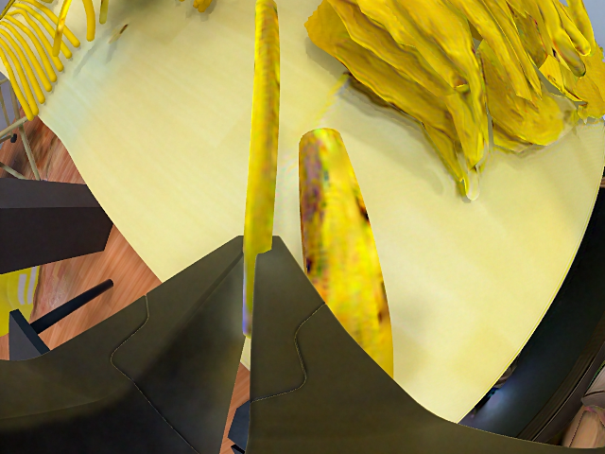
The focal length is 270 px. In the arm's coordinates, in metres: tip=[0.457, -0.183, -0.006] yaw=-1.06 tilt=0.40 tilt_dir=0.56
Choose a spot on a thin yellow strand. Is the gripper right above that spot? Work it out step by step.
Thin yellow strand: at (50, 72)
Going straight down, the gripper lands at: (283, 231)
Offset right in the picture ≈ -0.210 m
Offset up in the picture ≈ 0.139 m
Picture right, in the arm's axes = (cos(yaw), sin(yaw)) = (cos(-1.06), sin(-1.06)) = (0.489, -0.872)
Picture up, in the arm's axes = (-sin(yaw), cos(yaw)) = (0.872, 0.489)
Move = offset right * picture right + offset up * picture up = -0.210 * (0.489, -0.872) + 0.139 * (0.872, 0.489) = (0.019, 0.251) m
Target = tip + move = (0.457, -0.183) + (0.019, 0.251) = (0.476, 0.068) m
Length of the move = sqrt(0.019^2 + 0.251^2) = 0.252 m
Lined up (within 0.02 m)? 0.252 >= 0.02, so no
